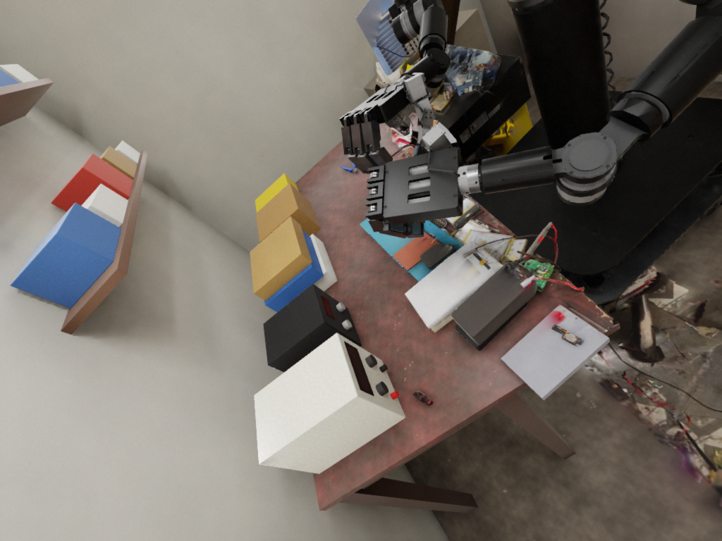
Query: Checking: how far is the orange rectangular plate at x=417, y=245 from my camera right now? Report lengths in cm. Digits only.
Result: 76.9
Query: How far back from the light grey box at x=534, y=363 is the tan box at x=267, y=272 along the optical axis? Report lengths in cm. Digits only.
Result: 36.3
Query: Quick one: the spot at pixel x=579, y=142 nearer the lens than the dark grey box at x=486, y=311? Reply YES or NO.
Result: YES
